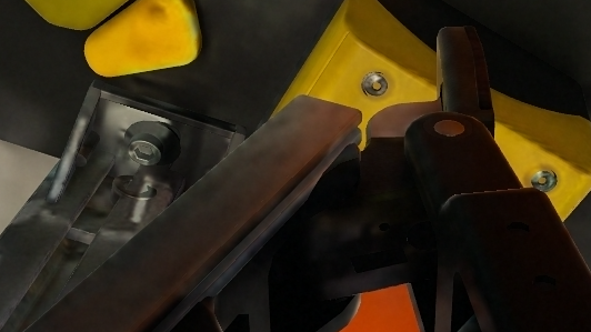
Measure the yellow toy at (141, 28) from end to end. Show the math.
Physical span ≈ 3.4 cm
Edge pixels: (88, 37), (197, 19)
Apparent span = √((197 − 88)² + (37 − 19)²) = 110 px
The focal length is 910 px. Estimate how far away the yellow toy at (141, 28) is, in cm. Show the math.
Distance from the camera = focal length × physical span / apparent span = 910 × 3.4 / 110 = 28.1 cm
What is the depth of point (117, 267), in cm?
9.1
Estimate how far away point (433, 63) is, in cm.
22.7
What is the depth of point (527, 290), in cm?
8.9
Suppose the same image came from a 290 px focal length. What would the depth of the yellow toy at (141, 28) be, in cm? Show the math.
Distance from the camera = focal length × physical span / apparent span = 290 × 3.4 / 110 = 9.0 cm
